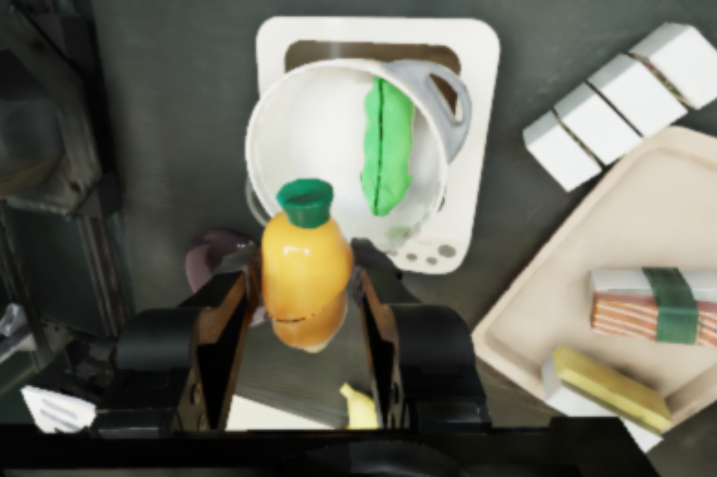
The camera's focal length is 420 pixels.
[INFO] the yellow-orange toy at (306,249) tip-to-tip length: 7.0 cm.
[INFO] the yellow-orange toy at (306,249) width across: 3.5 cm.
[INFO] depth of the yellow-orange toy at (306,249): 14.9 cm.
